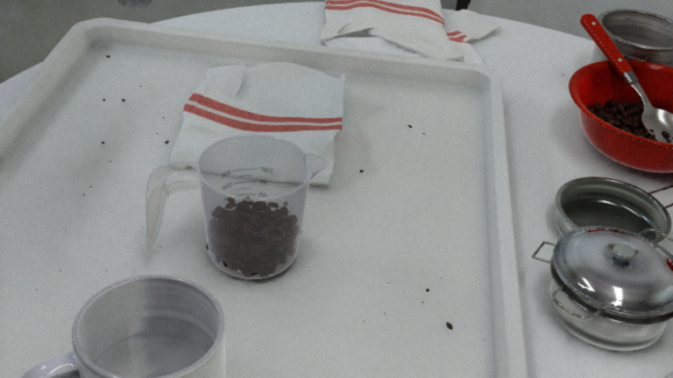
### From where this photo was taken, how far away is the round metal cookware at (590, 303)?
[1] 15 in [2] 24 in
2

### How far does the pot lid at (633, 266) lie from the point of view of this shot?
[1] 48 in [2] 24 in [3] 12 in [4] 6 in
2

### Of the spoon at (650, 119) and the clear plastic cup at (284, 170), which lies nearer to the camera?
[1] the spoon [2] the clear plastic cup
2

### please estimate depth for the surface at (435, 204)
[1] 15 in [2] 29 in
2

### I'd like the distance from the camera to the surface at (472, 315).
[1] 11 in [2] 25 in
2

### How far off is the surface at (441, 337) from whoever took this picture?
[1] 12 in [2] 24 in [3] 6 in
2

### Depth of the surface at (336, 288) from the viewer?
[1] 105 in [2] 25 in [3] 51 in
2

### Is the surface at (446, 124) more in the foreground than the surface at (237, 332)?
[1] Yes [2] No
2

